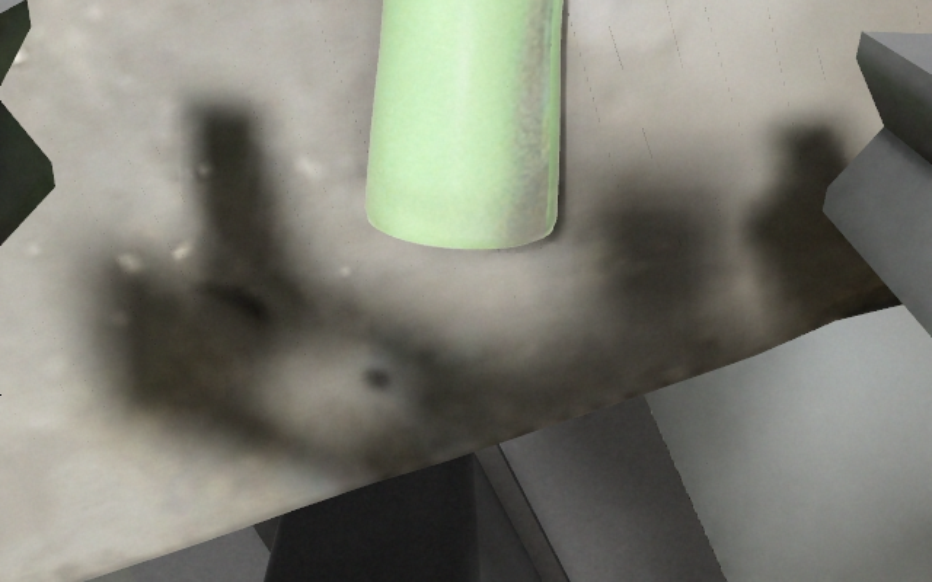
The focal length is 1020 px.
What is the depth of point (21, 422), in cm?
19.6
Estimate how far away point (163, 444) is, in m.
0.20
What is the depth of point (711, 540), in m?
0.86
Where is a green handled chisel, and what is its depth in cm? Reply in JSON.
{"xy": [501, 69], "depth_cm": 14.5}
